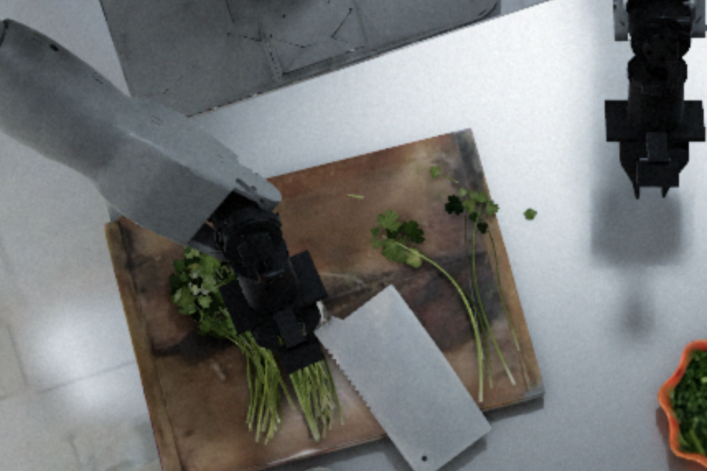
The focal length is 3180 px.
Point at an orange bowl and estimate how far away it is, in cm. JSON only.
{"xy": [668, 399], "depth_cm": 341.3}
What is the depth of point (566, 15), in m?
3.52
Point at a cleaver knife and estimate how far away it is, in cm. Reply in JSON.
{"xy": [422, 405], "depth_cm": 343.0}
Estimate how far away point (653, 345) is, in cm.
345.0
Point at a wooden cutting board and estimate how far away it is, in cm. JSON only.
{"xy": [350, 270], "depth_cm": 346.6}
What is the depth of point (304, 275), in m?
3.32
